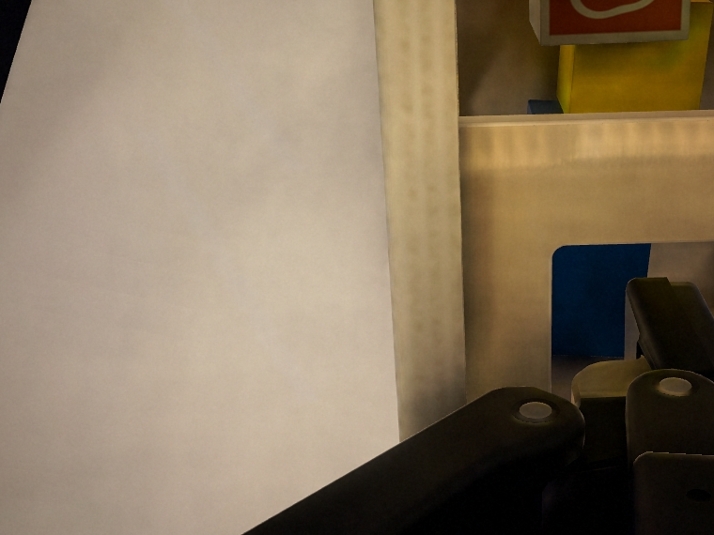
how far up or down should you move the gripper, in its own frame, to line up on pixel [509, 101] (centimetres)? up 1.8
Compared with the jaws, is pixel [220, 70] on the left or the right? left
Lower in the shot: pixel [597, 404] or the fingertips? pixel [597, 404]
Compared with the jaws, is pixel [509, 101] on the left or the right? left
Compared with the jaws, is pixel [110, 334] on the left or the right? left
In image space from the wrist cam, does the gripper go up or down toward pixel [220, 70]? up
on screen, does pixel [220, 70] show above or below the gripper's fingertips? above
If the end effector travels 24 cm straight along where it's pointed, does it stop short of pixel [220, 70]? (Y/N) N
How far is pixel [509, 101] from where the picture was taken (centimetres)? 25.6
